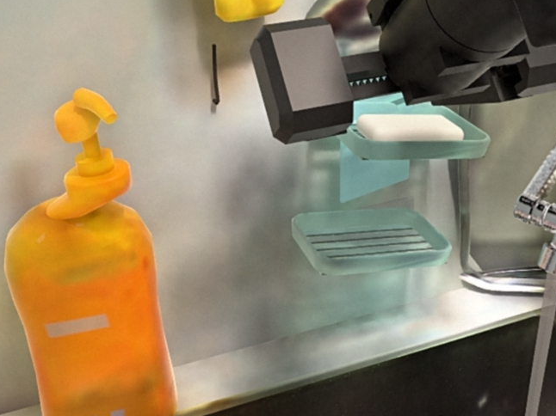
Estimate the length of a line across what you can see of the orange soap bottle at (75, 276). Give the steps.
Real size ≈ 10.3 cm
Opposite edges: (11, 293), (154, 256)
Apparent size = sqrt((154 - 11)^2 + (293 - 256)^2) = 148 px
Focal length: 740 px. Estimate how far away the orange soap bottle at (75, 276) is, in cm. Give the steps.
Depth = focal length * real size / apparent size = 740 * 10.3 / 148 = 51.5 cm
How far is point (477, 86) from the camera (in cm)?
40.0
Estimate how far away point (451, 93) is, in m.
0.397
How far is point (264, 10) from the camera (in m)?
0.544
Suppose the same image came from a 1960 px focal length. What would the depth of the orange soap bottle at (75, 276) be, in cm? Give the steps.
Depth = focal length * real size / apparent size = 1960 * 10.3 / 148 = 136.4 cm
